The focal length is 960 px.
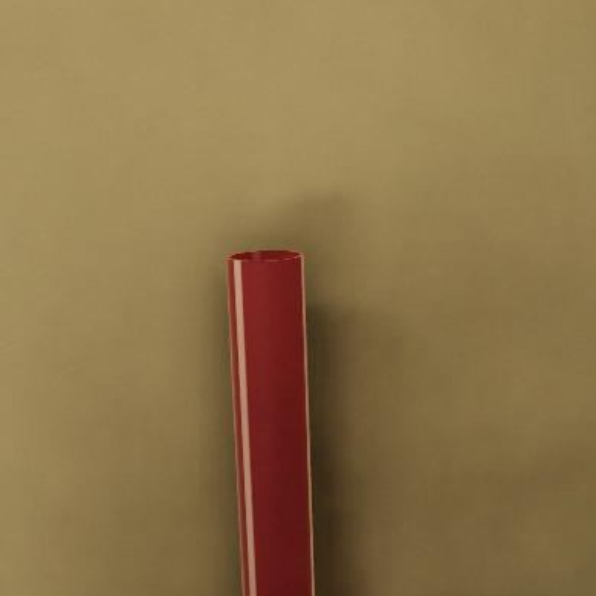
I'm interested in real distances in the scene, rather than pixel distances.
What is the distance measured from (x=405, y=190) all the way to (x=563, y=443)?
0.100ft

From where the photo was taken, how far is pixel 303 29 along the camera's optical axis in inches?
3.40

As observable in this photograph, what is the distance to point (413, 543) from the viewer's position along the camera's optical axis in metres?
0.098

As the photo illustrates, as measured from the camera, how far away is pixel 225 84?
8.7 cm

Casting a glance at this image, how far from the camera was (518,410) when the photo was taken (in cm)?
9.5

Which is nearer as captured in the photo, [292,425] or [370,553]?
[292,425]

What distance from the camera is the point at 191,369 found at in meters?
0.093

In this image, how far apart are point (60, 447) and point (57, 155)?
1.13 inches

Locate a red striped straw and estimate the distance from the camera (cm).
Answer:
[272, 457], 7.7 cm

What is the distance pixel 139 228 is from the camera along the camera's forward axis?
0.295 ft

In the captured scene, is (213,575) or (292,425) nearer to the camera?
(292,425)

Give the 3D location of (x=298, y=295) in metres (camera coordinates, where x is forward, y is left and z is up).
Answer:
(0.076, 0.000, 0.000)

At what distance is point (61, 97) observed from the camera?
87 mm

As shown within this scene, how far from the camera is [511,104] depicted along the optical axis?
0.291ft

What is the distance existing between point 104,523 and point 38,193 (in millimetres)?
34

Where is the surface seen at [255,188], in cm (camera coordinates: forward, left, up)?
(8.9, 0.4, 1.0)
